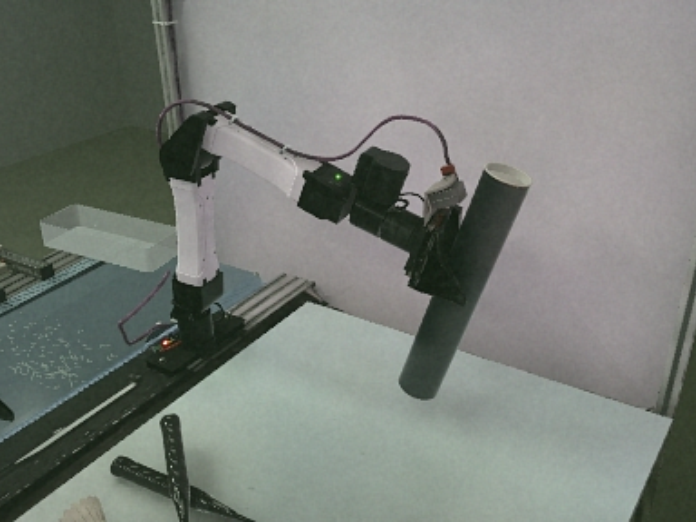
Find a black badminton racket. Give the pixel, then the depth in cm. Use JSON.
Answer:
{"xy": [136, 477], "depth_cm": 107.9}

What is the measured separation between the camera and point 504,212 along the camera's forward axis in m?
1.020

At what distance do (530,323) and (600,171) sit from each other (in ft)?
1.055

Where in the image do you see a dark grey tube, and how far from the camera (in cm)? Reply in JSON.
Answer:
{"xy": [473, 247], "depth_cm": 105.1}

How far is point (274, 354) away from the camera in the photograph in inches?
54.64

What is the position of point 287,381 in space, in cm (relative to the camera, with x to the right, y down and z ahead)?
(-10.5, 20.9, 131.3)

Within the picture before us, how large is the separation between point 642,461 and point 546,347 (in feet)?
0.969

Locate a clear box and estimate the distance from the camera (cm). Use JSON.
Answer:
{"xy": [136, 241], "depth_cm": 180.8}

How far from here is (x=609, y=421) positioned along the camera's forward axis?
120.6 centimetres

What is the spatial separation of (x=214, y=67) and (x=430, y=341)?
767 mm

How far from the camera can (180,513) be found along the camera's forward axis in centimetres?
99.0

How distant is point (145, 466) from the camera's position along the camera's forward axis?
1093 mm

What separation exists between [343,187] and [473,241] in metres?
0.216

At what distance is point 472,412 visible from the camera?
4.040 feet

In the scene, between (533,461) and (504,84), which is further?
(504,84)

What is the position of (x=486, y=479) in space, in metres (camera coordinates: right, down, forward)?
(0.202, 0.318, 1.095)

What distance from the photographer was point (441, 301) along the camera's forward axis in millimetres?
1110

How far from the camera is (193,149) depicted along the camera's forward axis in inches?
46.06

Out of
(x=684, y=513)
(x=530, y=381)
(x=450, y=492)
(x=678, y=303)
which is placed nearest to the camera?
(x=450, y=492)

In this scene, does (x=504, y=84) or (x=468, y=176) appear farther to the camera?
(x=468, y=176)
